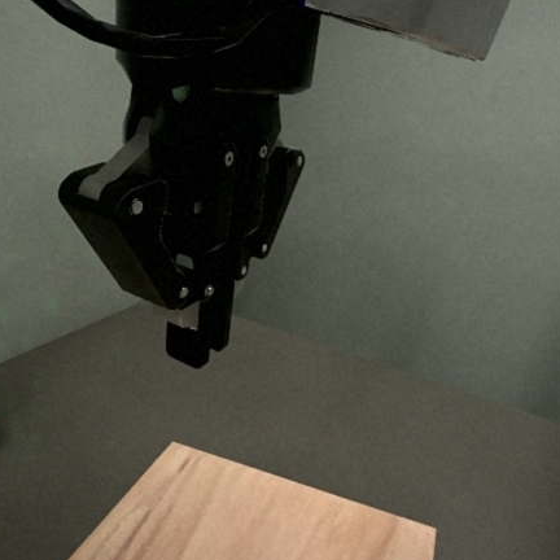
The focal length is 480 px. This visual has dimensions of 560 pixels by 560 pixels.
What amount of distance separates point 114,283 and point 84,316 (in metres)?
0.108

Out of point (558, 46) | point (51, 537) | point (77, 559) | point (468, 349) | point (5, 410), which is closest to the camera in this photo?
point (77, 559)

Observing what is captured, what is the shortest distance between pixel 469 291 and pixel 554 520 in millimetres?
1273

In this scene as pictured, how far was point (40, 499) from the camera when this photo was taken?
0.680m

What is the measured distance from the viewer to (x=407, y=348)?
2097mm

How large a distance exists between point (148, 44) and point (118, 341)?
3.381 feet

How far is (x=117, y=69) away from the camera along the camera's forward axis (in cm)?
105.9

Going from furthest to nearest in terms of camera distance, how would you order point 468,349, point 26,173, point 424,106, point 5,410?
point 468,349 > point 424,106 > point 26,173 > point 5,410

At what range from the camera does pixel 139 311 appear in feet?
4.034

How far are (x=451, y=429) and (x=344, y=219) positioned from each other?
4.359ft

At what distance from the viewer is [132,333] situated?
3.686 ft

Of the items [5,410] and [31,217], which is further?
[31,217]

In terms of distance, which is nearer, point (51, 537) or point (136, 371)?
point (51, 537)

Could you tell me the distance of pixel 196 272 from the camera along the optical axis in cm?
19.8

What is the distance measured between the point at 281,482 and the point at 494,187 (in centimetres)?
156.1

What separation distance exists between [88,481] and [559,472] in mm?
721

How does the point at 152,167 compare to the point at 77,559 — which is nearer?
the point at 152,167

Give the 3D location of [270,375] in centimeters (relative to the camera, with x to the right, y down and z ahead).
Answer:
(-2.0, 19.3, 99.0)

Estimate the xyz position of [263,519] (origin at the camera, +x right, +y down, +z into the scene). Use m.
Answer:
(-0.014, 0.203, 0.417)

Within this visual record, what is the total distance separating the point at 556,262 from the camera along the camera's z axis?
1.682 meters

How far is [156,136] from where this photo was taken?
15.7cm

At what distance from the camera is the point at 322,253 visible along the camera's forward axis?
219.1 centimetres

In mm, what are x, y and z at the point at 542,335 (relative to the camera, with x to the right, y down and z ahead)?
(957, 200, 1780)
